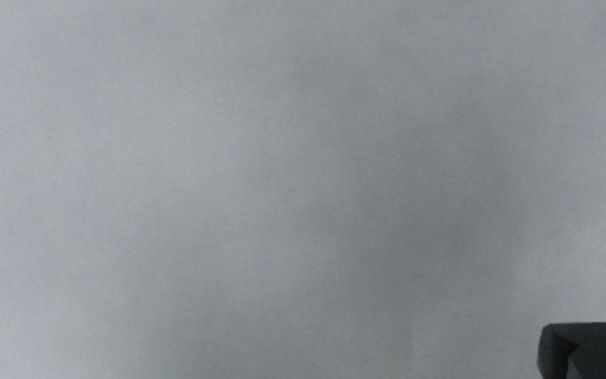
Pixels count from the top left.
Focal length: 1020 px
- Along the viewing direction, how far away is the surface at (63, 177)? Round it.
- ~61 centimetres.
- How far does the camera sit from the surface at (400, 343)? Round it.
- ~60 centimetres.
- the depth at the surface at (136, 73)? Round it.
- ~63 centimetres.
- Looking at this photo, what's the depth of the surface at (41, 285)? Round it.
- ~60 centimetres.
